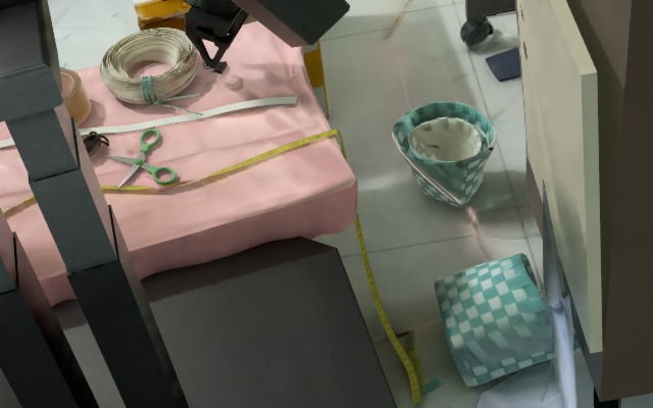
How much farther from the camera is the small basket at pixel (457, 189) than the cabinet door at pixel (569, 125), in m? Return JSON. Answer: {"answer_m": 0.57}
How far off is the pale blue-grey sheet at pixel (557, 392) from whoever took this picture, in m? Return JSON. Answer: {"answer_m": 1.57}
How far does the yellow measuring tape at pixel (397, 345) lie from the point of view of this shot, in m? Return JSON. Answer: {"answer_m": 1.63}
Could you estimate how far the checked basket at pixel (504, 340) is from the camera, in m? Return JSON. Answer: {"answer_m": 1.55}
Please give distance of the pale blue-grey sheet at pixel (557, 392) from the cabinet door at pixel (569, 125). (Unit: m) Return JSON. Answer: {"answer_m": 0.48}
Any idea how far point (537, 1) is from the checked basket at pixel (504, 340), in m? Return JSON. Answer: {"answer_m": 0.48}
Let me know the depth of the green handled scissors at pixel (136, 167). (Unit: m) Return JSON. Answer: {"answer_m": 1.58}
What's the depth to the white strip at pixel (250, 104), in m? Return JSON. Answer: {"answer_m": 1.64}
